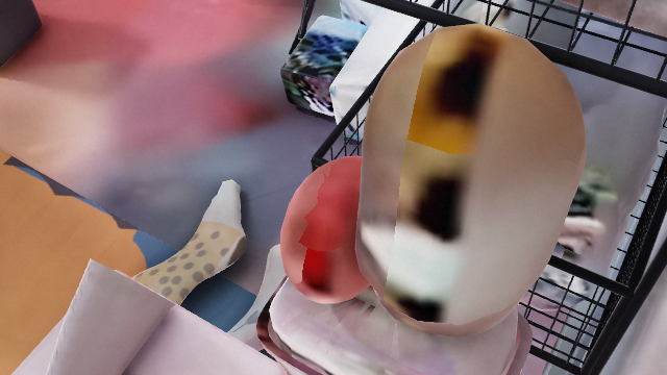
[INFO] spatial distance the brown rounded ornament at 460,101 to point 317,353: 14.4 centimetres
[INFO] the brown rounded ornament at 460,101 camera distance: 17.0 centimetres
[INFO] point 450,119 camera depth: 17.0 centimetres
[INFO] line length point 115,252 to point 544,58: 31.0 centimetres
